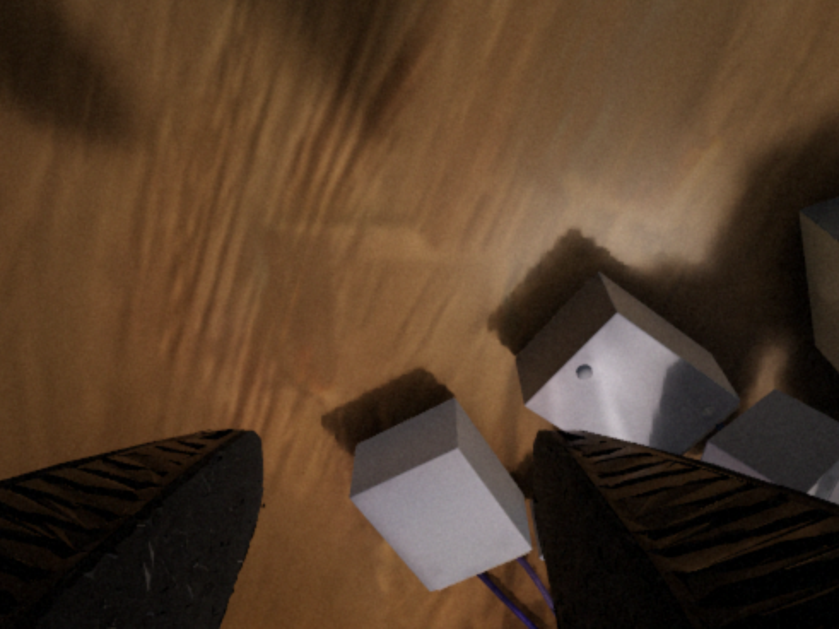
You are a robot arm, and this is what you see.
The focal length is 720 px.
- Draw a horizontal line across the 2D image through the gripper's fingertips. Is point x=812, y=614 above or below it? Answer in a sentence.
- Point x=812, y=614 appears below the gripper's fingertips in the 2D image.
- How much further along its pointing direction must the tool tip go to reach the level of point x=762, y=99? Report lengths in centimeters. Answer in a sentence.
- For the fingertips to be even with point x=762, y=99, the arm must advance 4.0 centimeters.
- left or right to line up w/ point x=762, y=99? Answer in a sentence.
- With the gripper as reference, point x=762, y=99 sits to the right.
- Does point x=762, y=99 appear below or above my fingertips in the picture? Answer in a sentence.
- In the picture, point x=762, y=99 is above the fingertips.
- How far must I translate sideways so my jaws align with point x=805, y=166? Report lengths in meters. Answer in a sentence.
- Centering the tool tip on point x=805, y=166 calls for a sideways translation of 0.071 meters to the right.
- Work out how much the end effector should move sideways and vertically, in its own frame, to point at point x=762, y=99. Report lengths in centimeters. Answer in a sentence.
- The gripper should go 6.1 centimeters to the right and 4.6 centimeters up.
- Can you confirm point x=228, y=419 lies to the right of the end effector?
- nope
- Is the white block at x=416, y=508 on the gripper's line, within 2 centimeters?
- nope
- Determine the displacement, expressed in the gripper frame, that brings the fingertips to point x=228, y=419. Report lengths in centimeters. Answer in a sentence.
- Go 3.9 centimeters to the left, 1.9 centimeters down and 5.5 centimeters forward.
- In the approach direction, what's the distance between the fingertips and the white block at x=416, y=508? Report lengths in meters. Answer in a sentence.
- The axial distance from the jaws to the white block at x=416, y=508 is 0.042 meters.
